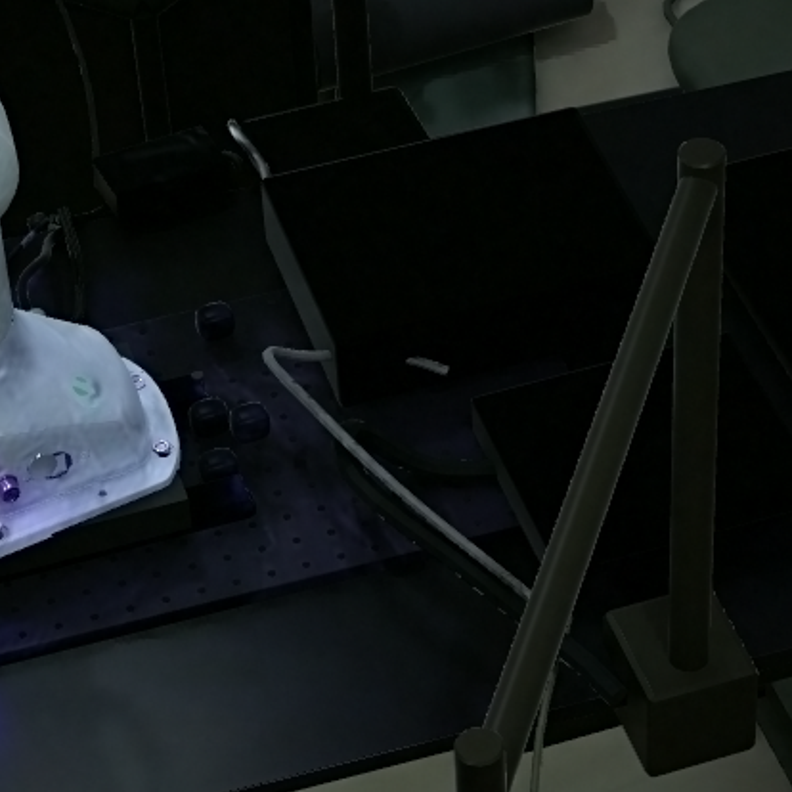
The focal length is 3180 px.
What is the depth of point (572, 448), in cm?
222.8
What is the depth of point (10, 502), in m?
2.14
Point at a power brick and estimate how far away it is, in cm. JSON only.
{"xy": [155, 165], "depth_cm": 249.3}
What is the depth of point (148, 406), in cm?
224.2
